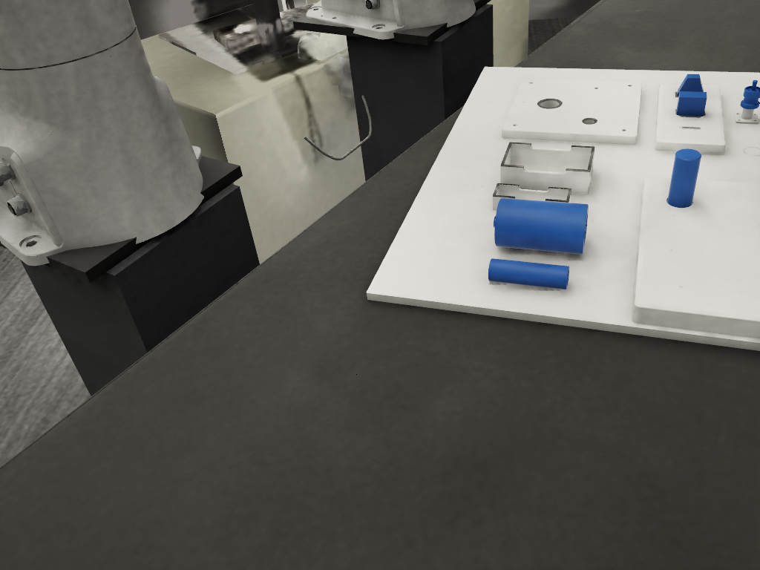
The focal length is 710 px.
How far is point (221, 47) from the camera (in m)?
1.463
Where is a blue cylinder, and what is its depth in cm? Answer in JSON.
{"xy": [545, 271], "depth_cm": 44.2}
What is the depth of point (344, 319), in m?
0.456
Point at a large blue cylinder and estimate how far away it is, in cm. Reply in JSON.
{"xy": [551, 222], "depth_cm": 45.8}
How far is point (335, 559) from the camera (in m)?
0.324
